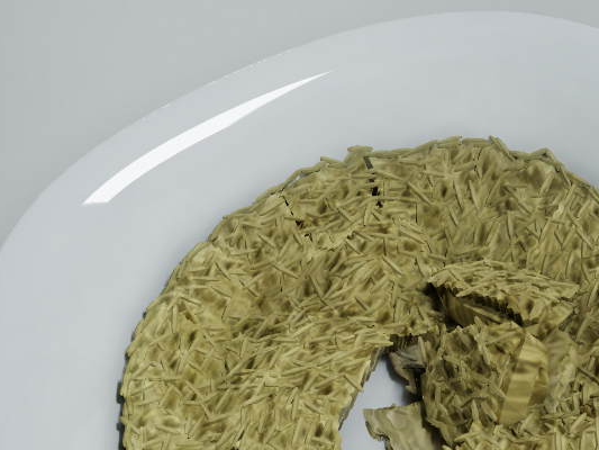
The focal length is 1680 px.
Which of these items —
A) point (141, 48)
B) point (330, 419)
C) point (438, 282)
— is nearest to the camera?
point (330, 419)

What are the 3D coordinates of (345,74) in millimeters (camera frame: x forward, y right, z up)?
(444, 12, 40)

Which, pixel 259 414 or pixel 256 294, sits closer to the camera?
pixel 259 414

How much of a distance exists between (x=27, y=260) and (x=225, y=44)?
0.120 m

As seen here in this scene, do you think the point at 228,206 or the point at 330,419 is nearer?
the point at 330,419

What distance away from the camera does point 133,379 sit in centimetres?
41.1

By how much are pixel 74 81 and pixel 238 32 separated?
5.2 cm

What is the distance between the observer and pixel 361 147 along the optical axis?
0.445 meters

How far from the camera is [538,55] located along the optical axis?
442mm

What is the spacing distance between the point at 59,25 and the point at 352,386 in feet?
0.571

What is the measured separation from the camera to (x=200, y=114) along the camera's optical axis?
1.432 ft

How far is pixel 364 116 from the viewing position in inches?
17.52

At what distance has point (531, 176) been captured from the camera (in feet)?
1.450

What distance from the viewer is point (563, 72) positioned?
17.30 inches

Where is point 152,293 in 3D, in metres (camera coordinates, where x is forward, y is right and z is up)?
(0.428, -0.038, -0.017)

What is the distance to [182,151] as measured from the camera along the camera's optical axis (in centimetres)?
43.3

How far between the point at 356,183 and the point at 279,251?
0.094ft

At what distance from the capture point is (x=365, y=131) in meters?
0.446

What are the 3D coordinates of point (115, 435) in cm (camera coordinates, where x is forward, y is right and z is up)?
(40.4, -4.4, -5.1)

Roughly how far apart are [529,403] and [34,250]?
126mm

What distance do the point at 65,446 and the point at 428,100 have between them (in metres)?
0.134

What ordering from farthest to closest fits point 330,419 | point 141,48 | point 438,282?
point 141,48 > point 438,282 > point 330,419
